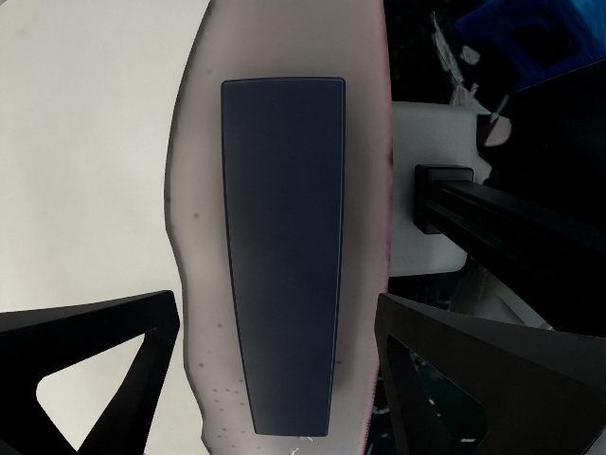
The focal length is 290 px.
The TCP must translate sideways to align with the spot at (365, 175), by three centimetres to the right.
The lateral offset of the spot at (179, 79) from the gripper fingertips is four centimetres to the left.
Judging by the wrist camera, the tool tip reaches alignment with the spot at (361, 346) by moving down.
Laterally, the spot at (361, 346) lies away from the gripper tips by four centimetres to the right.
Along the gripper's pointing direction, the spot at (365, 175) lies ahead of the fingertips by three centimetres.
